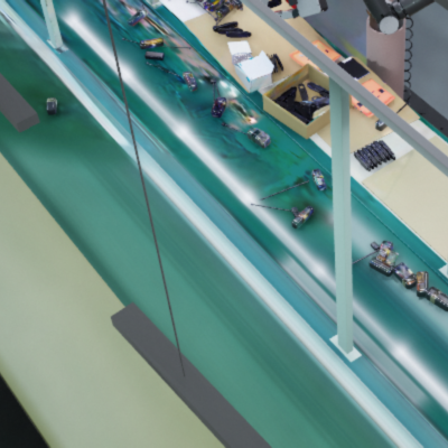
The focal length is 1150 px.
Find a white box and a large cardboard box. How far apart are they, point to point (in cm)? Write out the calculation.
White box: at (262, 71), depth: about 449.5 cm
Large cardboard box: at (324, 112), depth: about 430.7 cm
Difference across the image: about 29.4 cm
Depth difference = 449.5 - 430.7 = 18.8 cm
Total distance = sqrt(difference across the image^2 + depth difference^2) = sqrt(29.4^2 + 18.8^2) = 34.9 cm
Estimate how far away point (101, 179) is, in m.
4.266
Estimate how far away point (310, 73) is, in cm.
450.9
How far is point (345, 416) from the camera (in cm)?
353.7
